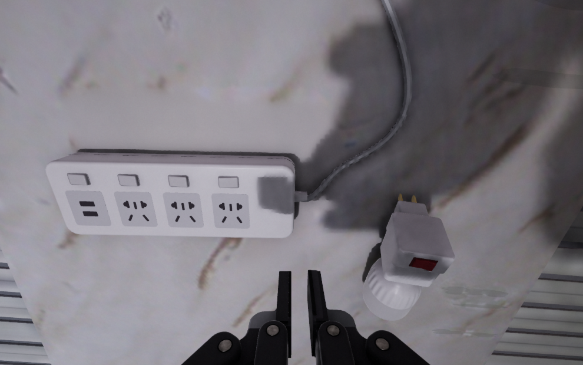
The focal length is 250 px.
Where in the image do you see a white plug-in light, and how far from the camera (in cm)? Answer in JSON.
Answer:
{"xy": [417, 250], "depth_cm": 19.0}

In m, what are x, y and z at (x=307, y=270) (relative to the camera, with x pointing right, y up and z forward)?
(0.018, -0.101, 0.290)

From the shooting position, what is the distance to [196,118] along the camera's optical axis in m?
0.224

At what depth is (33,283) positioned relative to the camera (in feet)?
0.981

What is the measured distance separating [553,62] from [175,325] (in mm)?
474

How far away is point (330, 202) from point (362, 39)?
0.145m

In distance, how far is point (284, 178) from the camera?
0.213 m

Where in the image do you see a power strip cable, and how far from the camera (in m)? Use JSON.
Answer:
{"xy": [402, 43], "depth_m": 0.195}

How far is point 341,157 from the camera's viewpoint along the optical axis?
9.33 inches

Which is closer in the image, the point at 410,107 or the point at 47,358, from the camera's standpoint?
the point at 410,107

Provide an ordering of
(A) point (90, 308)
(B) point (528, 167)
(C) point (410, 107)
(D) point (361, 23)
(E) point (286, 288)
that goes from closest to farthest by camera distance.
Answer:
(E) point (286, 288)
(D) point (361, 23)
(C) point (410, 107)
(B) point (528, 167)
(A) point (90, 308)

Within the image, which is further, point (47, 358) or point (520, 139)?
point (47, 358)

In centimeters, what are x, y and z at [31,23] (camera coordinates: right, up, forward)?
(-20.1, 12.3, 19.6)

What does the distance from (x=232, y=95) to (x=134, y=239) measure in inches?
7.47

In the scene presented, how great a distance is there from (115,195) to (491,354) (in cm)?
49.6

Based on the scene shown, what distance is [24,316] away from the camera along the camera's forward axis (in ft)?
1.059

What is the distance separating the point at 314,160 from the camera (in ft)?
0.782

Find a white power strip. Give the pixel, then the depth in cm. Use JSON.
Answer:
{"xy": [184, 196], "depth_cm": 21.9}

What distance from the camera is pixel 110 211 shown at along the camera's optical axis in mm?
226

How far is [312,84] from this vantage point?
0.697ft
